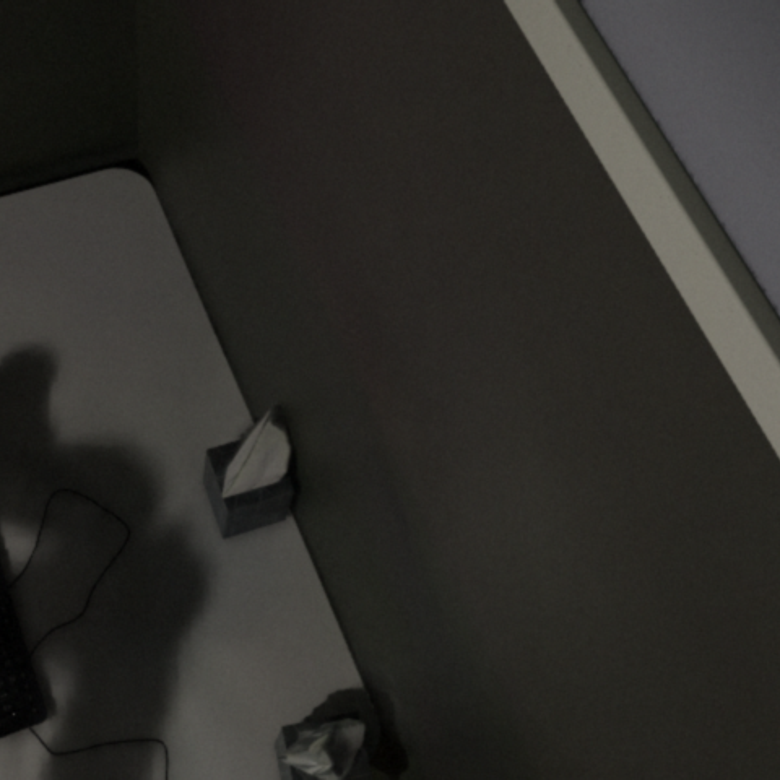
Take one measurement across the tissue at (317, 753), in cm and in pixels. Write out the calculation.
True size ~ 7.8 cm
Opposite edges: (309, 773), (332, 721)
Size in pixels = sqrt((332 - 309)**2 + (773 - 721)**2) = 57 px
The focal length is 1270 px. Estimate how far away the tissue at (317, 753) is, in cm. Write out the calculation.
Depth = focal length * true size / size in pixels = 1270 * 7.8 / 57 = 173.8 cm
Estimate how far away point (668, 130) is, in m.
0.831
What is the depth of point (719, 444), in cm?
88.5
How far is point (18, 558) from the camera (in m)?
2.074
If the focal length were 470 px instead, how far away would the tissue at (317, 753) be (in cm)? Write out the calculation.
Depth = focal length * true size / size in pixels = 470 * 7.8 / 57 = 64.3 cm
